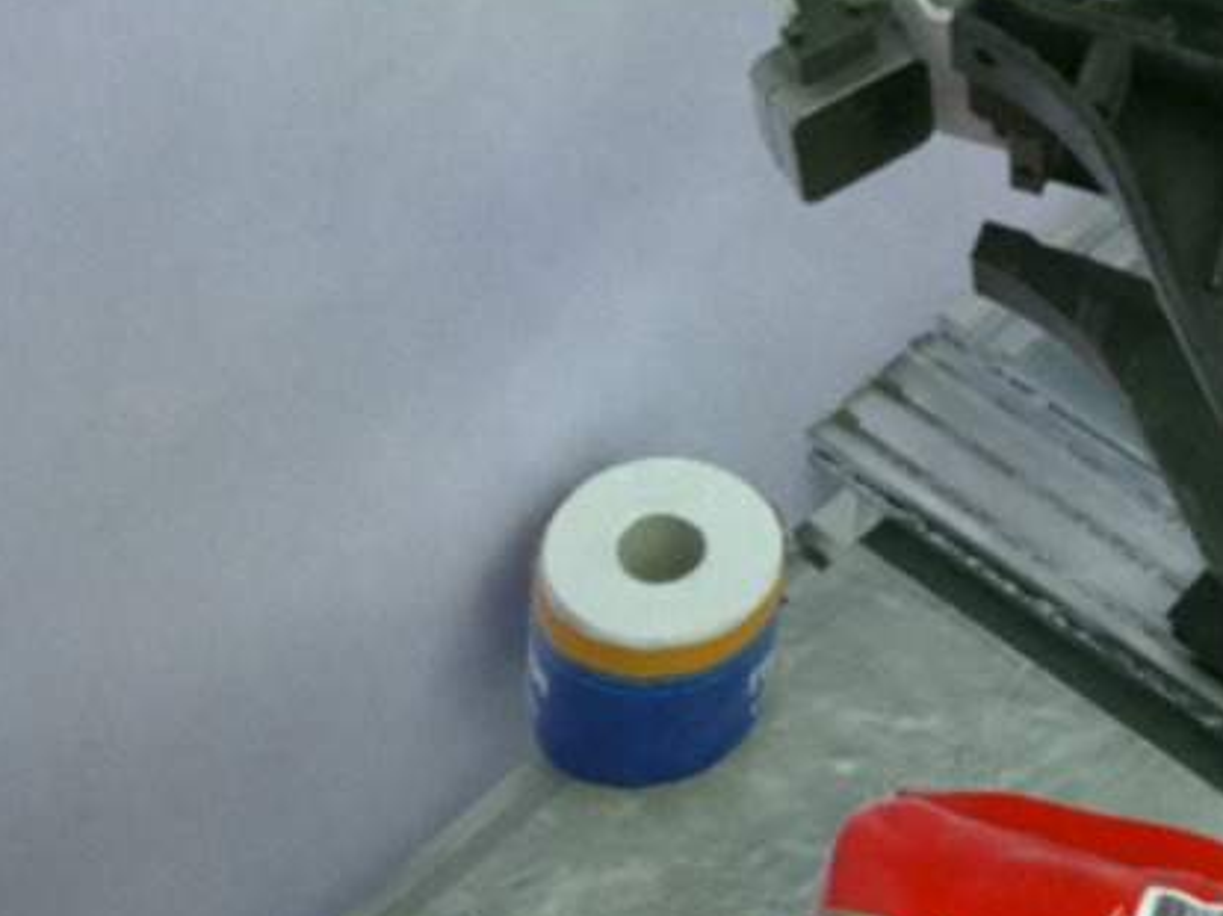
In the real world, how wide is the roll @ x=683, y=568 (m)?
around 0.10 m
